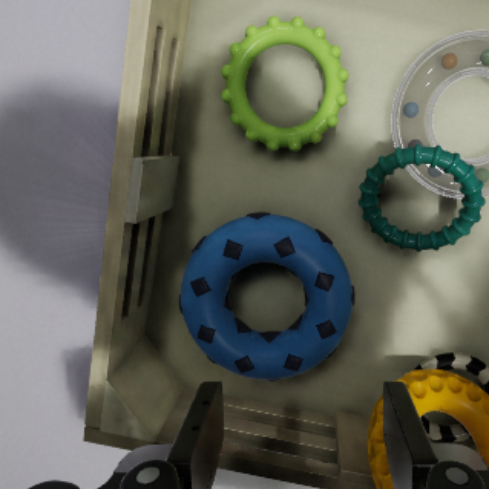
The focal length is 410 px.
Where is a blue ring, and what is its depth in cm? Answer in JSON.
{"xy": [226, 255], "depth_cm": 21.1}
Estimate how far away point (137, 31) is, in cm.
17.1
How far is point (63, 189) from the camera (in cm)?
24.0
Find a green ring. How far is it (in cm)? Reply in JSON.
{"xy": [373, 218], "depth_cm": 22.1}
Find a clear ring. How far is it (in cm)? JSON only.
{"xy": [449, 57], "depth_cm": 19.4}
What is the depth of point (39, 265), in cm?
25.0
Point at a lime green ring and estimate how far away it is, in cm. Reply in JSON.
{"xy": [313, 43], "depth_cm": 20.5}
